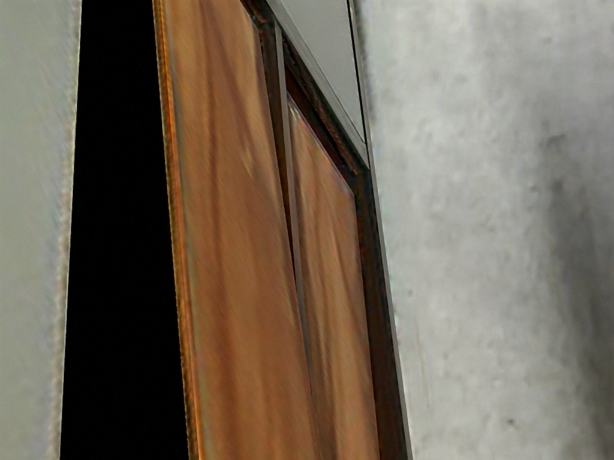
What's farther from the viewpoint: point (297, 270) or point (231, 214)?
Point (297, 270)
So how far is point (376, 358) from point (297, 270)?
~153 millimeters
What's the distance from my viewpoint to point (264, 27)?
~530 millimeters
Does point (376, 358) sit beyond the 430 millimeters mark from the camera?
Yes
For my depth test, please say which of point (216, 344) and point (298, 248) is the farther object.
Point (298, 248)
